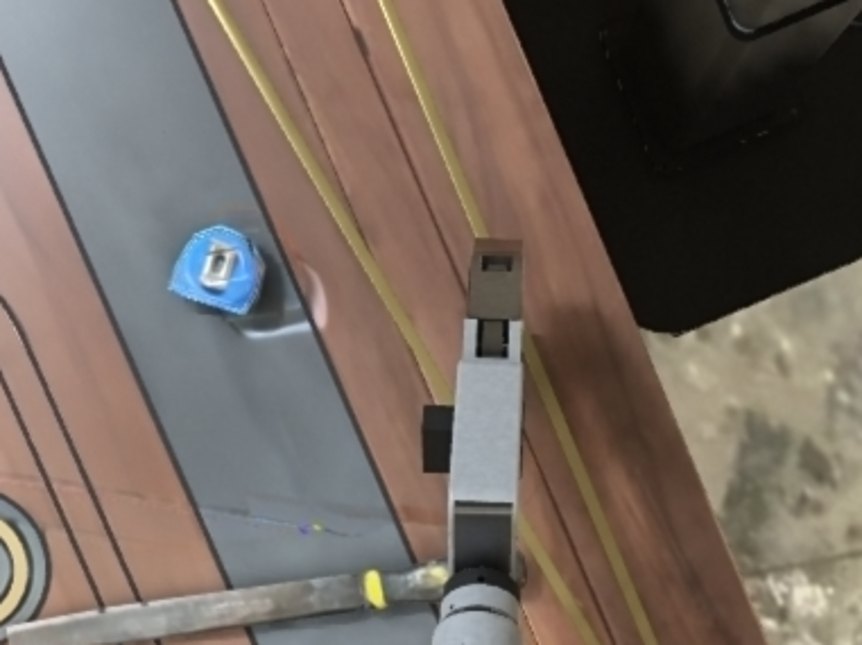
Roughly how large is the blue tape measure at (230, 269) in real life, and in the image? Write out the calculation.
Real span ~ 6.0 cm
Endpoints: (181, 253), (262, 280)
Span in the image = sqrt((262 - 181)**2 + (280 - 253)**2) = 85 px
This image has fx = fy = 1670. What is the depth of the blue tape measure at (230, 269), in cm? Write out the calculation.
Depth = focal length * real span / span in the image = 1670 * 6.0 / 85 = 117.9 cm
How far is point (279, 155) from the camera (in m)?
1.229
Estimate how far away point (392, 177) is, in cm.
123.2
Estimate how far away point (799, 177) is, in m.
1.894
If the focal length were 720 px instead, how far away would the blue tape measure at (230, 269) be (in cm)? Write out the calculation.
Depth = focal length * real span / span in the image = 720 * 6.0 / 85 = 50.8 cm
